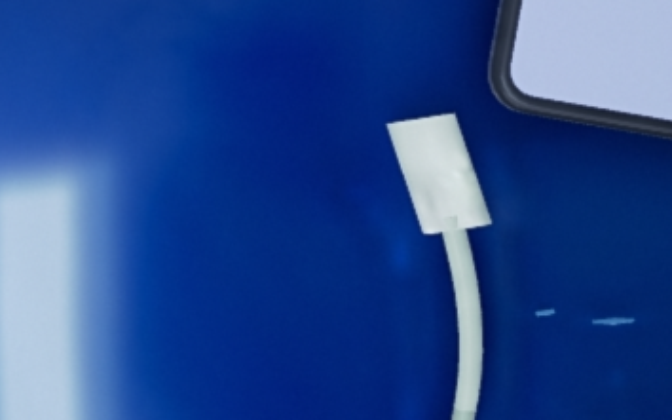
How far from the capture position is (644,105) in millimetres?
338

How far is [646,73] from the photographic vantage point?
1.106 ft

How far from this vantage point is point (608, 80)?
0.337 m

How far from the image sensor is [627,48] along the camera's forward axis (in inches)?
13.26

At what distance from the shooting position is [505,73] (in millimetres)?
336

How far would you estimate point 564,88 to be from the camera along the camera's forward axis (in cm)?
33.7

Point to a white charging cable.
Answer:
(458, 265)

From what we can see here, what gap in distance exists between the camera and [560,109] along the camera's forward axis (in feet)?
1.106

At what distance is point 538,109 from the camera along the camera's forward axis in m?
0.337
